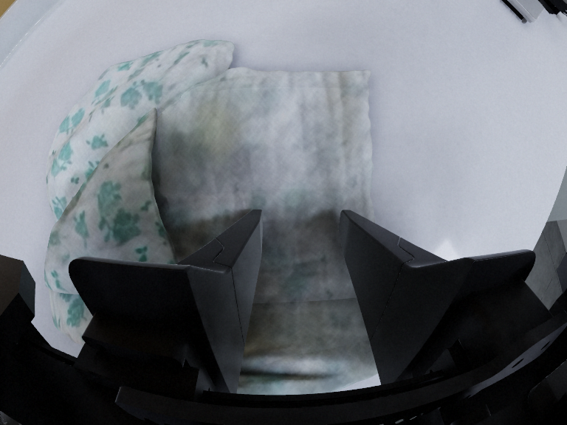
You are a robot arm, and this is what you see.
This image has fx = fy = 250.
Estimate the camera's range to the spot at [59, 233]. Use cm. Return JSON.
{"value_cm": 8.3}
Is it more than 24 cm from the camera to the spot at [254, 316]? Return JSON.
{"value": false}
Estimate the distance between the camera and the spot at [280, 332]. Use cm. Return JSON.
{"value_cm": 10.5}
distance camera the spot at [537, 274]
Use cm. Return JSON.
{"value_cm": 94.9}
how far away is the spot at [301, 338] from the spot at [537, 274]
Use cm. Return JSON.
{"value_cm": 185.8}
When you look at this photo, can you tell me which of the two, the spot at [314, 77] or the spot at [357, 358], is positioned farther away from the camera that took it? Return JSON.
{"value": "spot at [314, 77]"}
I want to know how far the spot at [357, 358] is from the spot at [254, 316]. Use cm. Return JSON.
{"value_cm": 5.3}
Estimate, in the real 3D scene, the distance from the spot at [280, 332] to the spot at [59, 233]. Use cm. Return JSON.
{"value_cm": 11.6}
